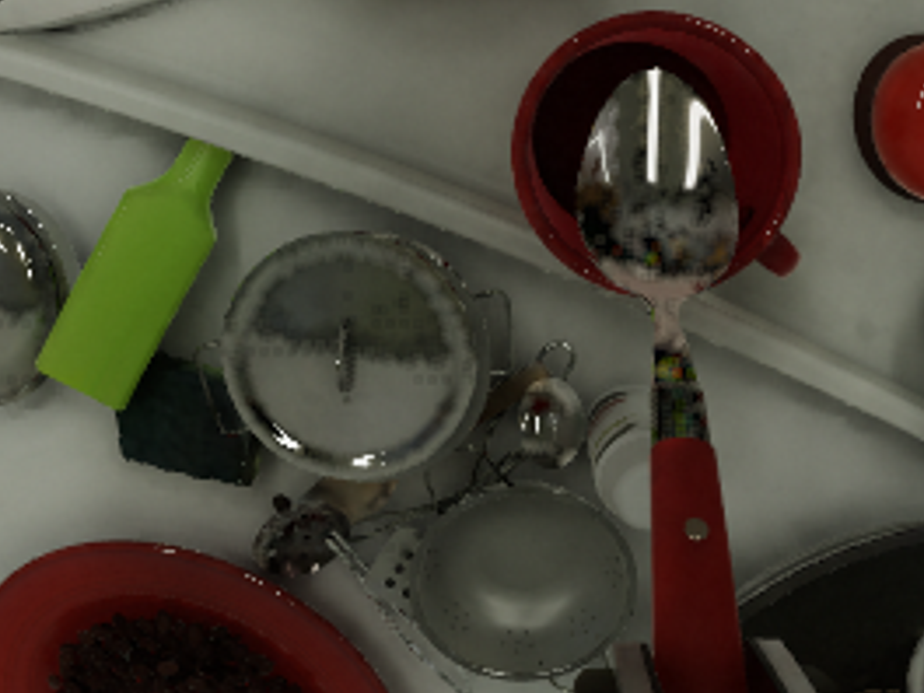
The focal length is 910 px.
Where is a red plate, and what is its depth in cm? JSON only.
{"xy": [61, 596], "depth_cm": 41.5}
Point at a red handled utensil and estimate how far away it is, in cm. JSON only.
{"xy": [659, 218], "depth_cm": 22.0}
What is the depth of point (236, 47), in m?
0.322
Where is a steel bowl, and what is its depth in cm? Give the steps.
Pixel: (488, 586)
Opposite edges: (423, 535), (622, 630)
Size in the image = sqrt((622 - 423)^2 + (630 - 535)^2) = 221 px
Actual size ≈ 9.6 cm
Depth = focal length * actual size / size in the image = 910 * 9.6 / 221 = 39.5 cm
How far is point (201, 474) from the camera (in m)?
0.385
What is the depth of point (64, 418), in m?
0.394
